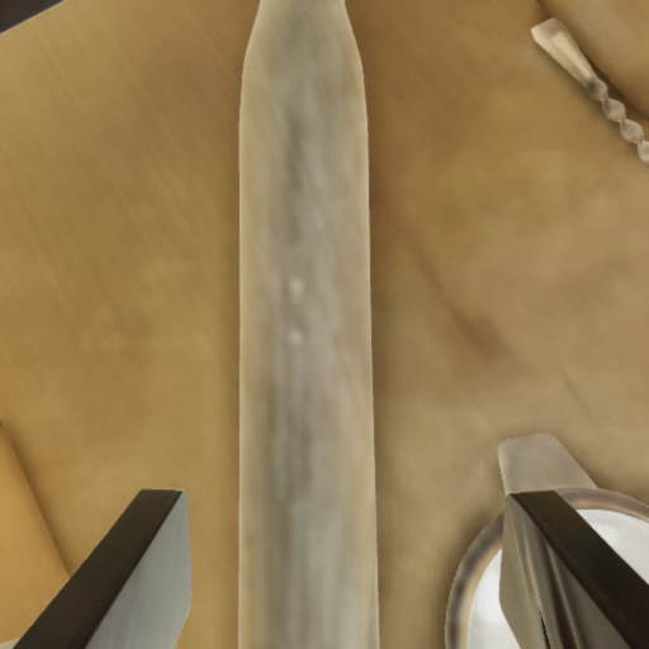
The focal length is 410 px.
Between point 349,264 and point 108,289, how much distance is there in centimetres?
8.9

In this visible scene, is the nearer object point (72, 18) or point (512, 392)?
point (512, 392)

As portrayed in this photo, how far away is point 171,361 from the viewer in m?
0.134

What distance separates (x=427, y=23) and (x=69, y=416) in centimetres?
19.2

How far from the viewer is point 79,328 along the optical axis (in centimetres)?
13.8

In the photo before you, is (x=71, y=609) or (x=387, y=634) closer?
(x=71, y=609)

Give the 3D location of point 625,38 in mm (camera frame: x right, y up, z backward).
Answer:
(101, 96, -137)

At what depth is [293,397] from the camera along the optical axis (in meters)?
0.092

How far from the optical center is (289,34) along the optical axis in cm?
11.1

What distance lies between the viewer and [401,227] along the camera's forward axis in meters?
0.140

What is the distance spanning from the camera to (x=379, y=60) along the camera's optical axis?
154 mm

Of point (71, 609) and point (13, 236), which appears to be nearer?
point (71, 609)

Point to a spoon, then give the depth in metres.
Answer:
(553, 36), 0.149 metres

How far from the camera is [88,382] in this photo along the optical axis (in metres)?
0.134

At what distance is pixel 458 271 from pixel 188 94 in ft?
0.395

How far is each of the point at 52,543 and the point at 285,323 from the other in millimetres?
103

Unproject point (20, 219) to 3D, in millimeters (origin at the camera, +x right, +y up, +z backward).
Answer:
(-109, 38, -147)

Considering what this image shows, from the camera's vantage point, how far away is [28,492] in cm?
12.6
